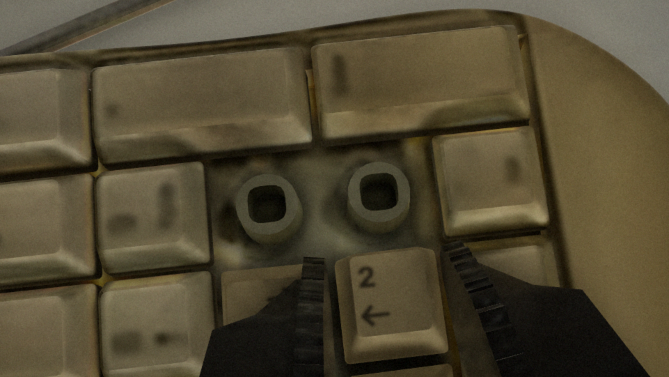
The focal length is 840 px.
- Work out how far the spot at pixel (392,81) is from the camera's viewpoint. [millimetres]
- 143 millimetres
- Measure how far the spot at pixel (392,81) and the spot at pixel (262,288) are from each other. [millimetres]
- 41 millimetres
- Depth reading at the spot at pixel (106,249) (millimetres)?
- 136 millimetres
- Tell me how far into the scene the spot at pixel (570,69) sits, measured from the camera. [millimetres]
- 148 millimetres
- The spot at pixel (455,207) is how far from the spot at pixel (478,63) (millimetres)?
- 26 millimetres
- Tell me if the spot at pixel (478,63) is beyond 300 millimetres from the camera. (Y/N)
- N
